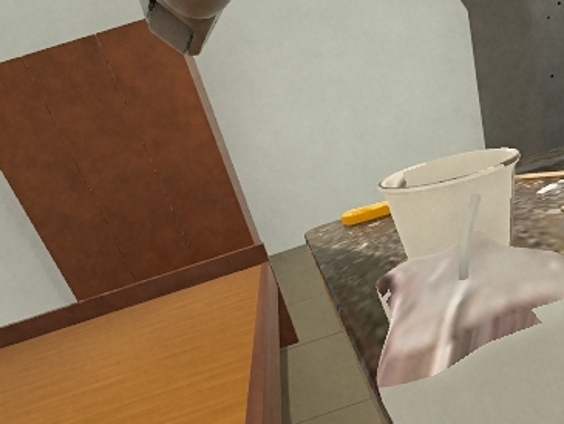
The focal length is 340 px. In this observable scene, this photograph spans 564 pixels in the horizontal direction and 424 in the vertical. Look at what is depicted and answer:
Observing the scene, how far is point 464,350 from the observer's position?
0.169 ft

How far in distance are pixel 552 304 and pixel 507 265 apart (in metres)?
0.016

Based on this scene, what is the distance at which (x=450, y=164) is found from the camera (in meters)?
0.174

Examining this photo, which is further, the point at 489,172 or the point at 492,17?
the point at 492,17

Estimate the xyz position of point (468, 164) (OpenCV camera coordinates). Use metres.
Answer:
(0.097, -0.022, 0.168)

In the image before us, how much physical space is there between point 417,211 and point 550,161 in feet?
0.669

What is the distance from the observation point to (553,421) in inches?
2.28

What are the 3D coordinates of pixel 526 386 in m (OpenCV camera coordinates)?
(0.047, 0.033, 0.055)

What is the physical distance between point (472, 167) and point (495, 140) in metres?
0.552

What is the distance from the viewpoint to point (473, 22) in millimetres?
607

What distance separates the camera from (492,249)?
79 millimetres

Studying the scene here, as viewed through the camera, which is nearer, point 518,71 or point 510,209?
point 510,209

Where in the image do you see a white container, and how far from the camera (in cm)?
[498, 333], 5.3 cm

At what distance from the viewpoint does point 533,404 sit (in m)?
0.057

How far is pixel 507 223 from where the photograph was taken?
0.439 ft

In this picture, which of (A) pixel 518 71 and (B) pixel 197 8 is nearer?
(B) pixel 197 8

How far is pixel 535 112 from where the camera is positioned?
0.504 meters

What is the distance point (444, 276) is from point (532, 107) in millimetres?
582
